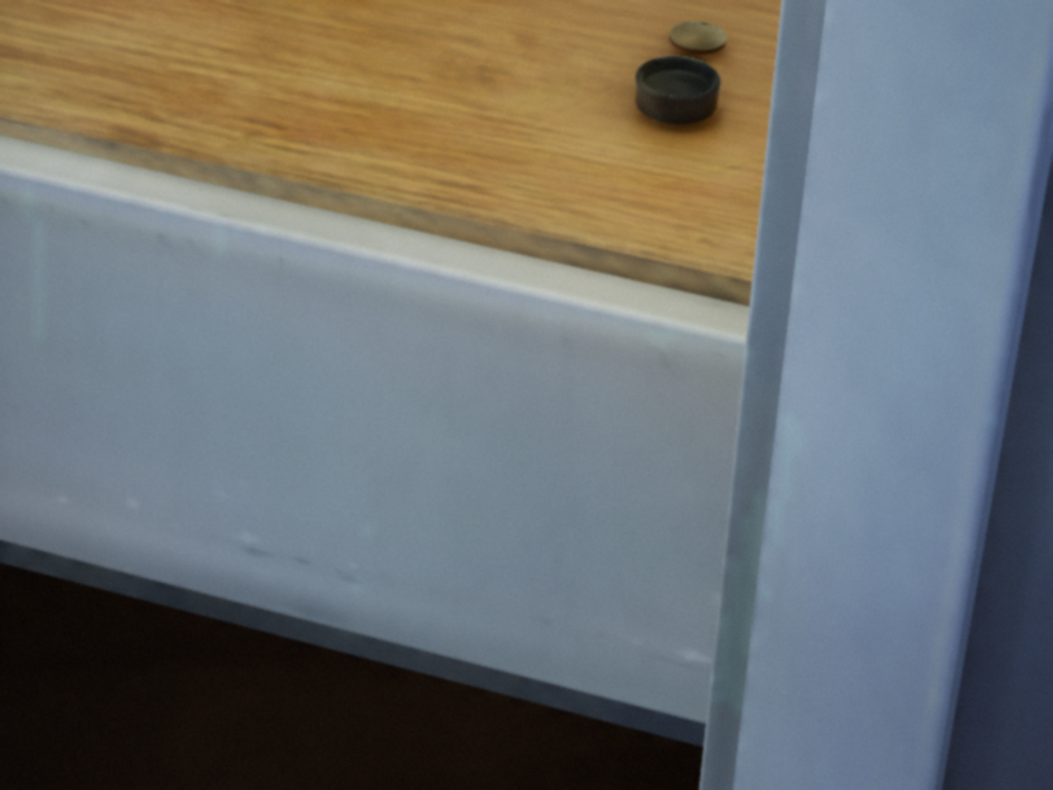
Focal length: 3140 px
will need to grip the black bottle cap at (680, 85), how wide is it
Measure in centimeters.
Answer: Just about 2.5 cm.
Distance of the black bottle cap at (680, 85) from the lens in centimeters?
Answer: 94.3 cm from the camera.
